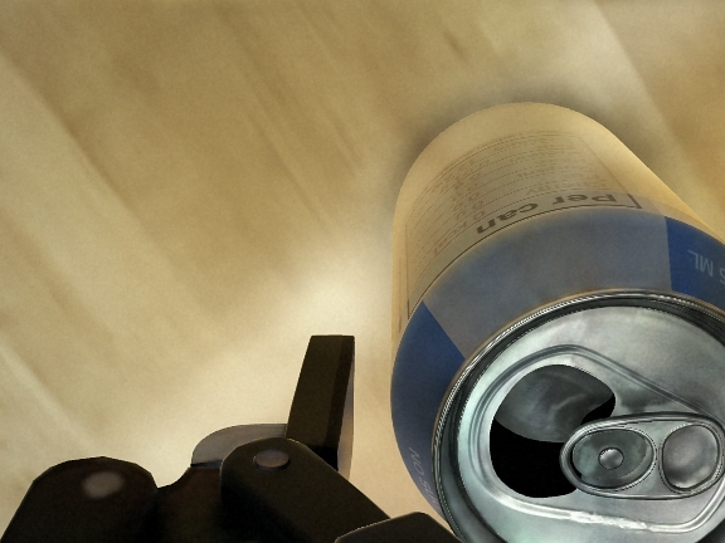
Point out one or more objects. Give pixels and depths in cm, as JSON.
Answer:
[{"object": "soda can", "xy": [601, 381], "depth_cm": 14.2}]

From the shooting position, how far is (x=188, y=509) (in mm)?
112

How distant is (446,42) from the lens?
0.242 m

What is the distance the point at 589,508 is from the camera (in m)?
0.149

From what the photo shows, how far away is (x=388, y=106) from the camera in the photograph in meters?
0.248

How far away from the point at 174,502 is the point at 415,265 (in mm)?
74

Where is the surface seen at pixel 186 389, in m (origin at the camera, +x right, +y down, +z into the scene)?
(-0.051, 0.034, 0.278)

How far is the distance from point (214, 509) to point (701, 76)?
0.183 m

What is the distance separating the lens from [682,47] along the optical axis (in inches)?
9.46

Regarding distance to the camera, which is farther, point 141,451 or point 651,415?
point 141,451

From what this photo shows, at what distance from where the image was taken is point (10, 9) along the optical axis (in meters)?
0.243

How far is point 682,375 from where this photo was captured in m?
0.140

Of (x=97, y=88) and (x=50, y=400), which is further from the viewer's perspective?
(x=50, y=400)

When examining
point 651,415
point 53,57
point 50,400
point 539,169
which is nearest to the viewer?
point 651,415

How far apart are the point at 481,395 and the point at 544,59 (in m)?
0.126

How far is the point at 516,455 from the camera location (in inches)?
8.03

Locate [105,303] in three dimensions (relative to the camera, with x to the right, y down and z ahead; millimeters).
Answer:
(-72, 9, 269)

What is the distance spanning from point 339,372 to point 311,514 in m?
0.041
